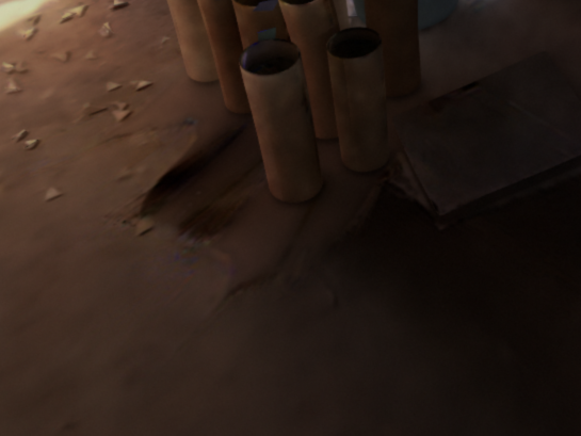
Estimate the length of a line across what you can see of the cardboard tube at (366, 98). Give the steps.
Physical span ≈ 11.7 cm
Opposite edges: (333, 103), (385, 96)
Apparent span = √((385 - 333)² + (103 - 96)²) = 52 px
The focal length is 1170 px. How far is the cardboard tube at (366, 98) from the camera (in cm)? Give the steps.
Depth = focal length · physical span / apparent span = 1170 · 11.7 / 52 = 263.2 cm
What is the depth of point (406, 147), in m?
2.79
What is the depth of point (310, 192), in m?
2.75
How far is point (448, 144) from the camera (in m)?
2.76
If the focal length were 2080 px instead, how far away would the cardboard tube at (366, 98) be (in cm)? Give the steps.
Depth = focal length · physical span / apparent span = 2080 · 11.7 / 52 = 468.0 cm
